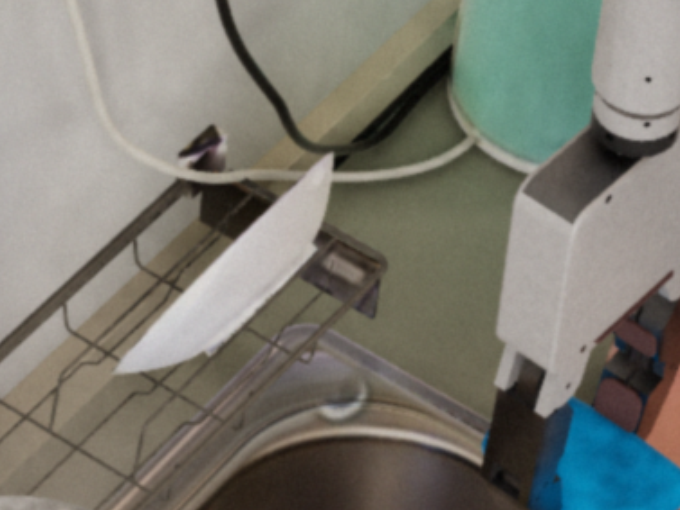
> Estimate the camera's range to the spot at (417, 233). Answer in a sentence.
I'd estimate 2.26 m.
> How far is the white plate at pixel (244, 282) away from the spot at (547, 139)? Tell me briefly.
~0.37 m
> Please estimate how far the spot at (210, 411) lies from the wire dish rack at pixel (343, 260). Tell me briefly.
~0.13 m
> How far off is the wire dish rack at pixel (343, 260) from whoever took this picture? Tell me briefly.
Somewhere near 2.12 m.
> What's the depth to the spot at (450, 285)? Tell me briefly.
Maybe 2.23 m.
